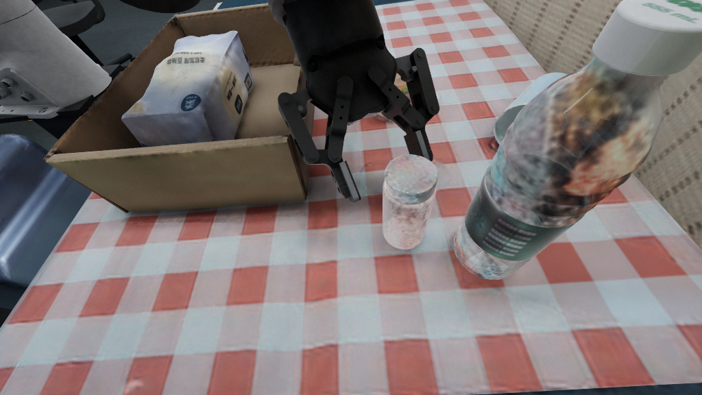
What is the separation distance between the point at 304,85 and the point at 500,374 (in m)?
0.361

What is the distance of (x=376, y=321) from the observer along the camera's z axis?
247mm

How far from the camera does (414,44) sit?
53.8 centimetres

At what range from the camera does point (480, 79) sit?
17.67 inches

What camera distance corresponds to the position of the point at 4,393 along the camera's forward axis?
0.796ft

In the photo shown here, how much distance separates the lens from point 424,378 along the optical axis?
21.8cm

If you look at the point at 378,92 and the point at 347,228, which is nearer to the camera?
the point at 378,92

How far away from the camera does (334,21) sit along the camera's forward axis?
187mm

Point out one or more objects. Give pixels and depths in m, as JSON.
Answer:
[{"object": "cylindrical container", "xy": [400, 222], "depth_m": 0.237}, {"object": "bottle", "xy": [578, 125], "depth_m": 0.120}]

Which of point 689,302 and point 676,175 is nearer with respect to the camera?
point 689,302

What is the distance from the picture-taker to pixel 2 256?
15.32 inches

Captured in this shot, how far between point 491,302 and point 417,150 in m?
0.160

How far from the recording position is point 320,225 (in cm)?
31.3

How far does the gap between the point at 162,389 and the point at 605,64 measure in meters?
0.375

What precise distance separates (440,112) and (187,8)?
1.109 feet

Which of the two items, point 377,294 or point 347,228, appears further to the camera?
point 347,228

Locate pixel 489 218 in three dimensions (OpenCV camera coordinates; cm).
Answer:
(10.1, 1.5, 19.1)

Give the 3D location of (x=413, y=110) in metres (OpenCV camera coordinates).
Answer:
(0.056, -0.078, 0.234)
